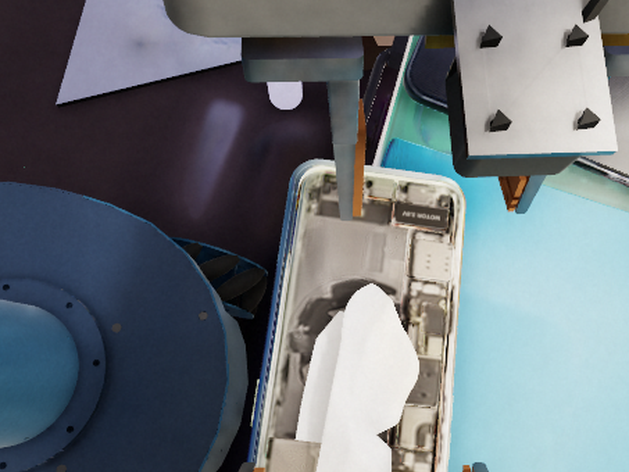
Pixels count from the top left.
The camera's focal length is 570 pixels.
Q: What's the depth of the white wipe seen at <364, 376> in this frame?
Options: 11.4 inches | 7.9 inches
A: 7.9 inches
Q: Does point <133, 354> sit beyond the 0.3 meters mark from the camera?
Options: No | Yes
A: Yes
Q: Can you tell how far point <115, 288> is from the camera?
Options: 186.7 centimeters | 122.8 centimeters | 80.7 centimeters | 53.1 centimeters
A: 80.7 centimeters
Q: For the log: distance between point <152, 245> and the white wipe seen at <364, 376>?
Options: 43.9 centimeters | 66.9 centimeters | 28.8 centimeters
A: 66.9 centimeters
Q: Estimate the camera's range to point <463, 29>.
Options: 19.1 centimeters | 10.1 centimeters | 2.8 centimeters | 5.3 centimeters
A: 10.1 centimeters
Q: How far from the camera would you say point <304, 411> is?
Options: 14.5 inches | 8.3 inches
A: 8.3 inches
